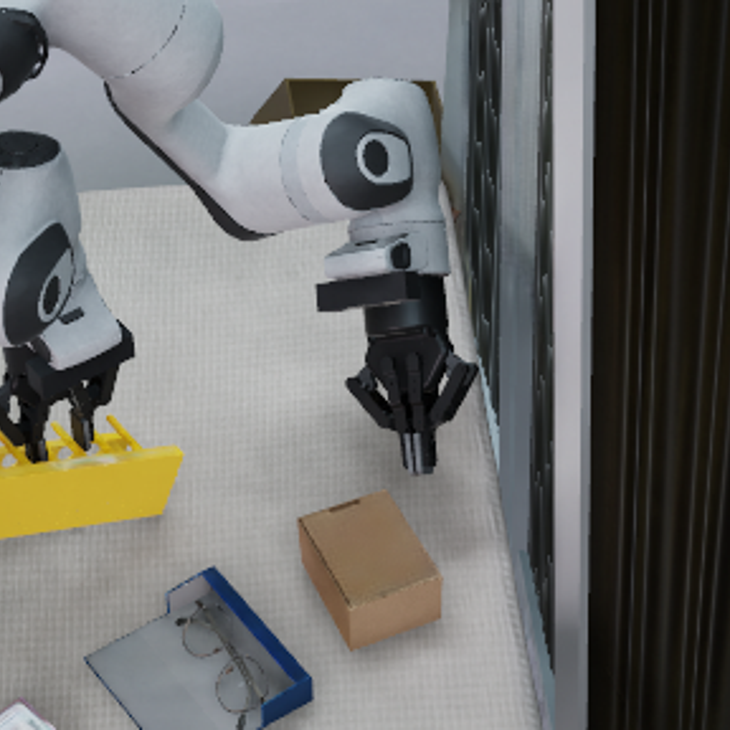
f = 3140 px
The estimated width of the brown cardboard box at pixel (396, 591) is 0.11 meters.
